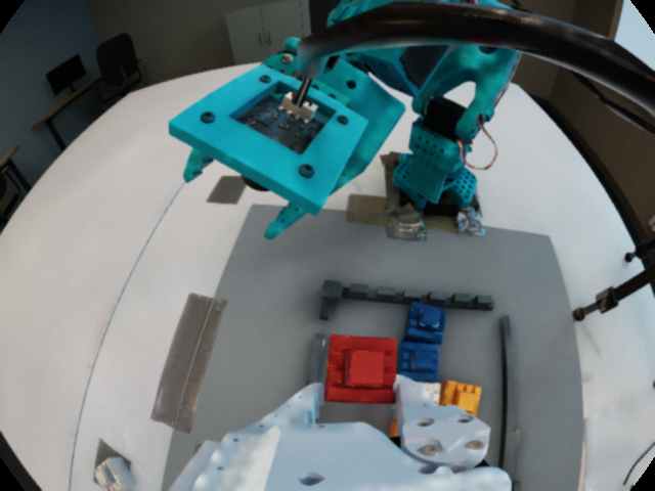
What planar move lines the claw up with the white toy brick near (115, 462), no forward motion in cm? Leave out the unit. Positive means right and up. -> (-21.4, -13.3)
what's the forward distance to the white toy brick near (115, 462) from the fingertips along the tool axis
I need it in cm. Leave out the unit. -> 2.5
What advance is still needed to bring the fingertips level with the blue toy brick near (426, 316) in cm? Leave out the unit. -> 7.6
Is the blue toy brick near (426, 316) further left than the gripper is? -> No
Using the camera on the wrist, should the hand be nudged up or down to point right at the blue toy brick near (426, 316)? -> up
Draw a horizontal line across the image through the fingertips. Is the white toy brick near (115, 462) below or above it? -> Below
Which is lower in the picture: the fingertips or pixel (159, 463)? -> Pixel (159, 463)
